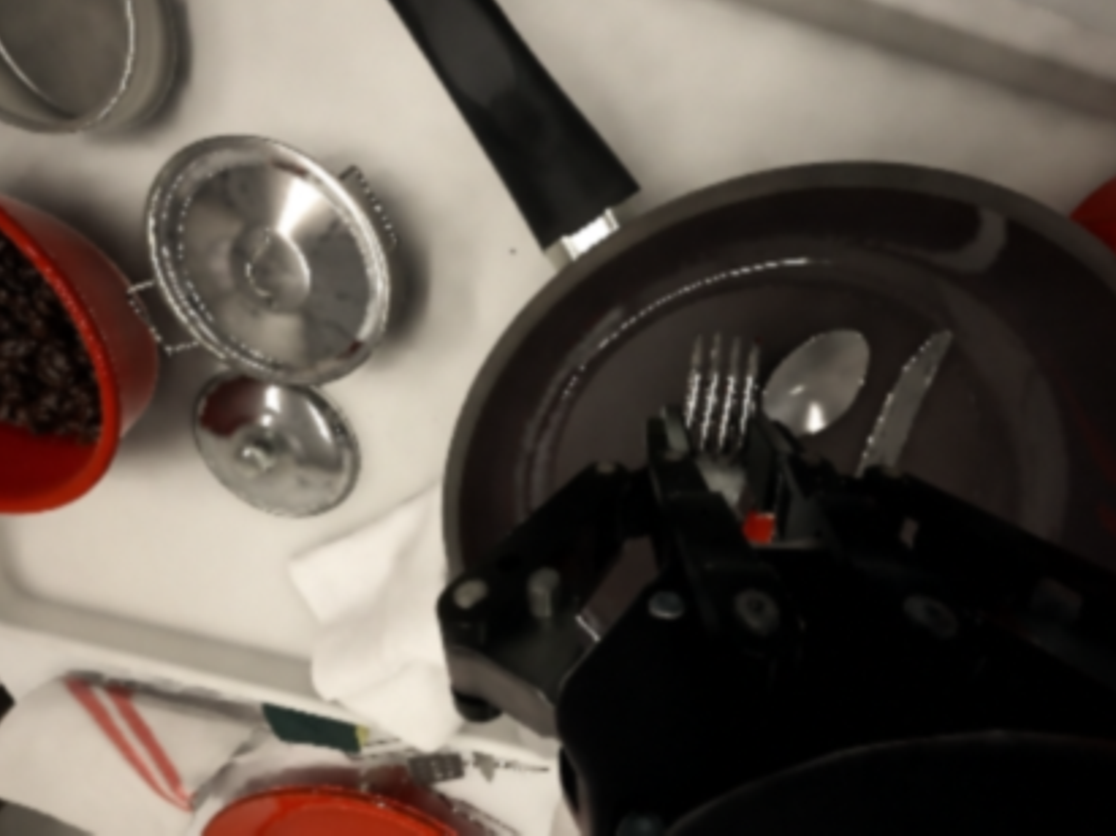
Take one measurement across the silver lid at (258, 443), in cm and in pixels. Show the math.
Real size ≈ 9.0 cm
Edge pixels: (193, 430), (360, 463)
Size in the image = √((360 − 193)² + (463 − 430)²) = 170 px
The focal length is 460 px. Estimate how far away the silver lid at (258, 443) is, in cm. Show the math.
Distance from the camera = focal length × real size / size in the image = 460 × 9.0 / 170 = 24.4 cm
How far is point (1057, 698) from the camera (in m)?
0.07
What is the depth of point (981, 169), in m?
0.20
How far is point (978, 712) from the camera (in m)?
0.06
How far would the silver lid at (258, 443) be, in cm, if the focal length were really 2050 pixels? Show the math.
Distance from the camera = focal length × real size / size in the image = 2050 × 9.0 / 170 = 108.5 cm
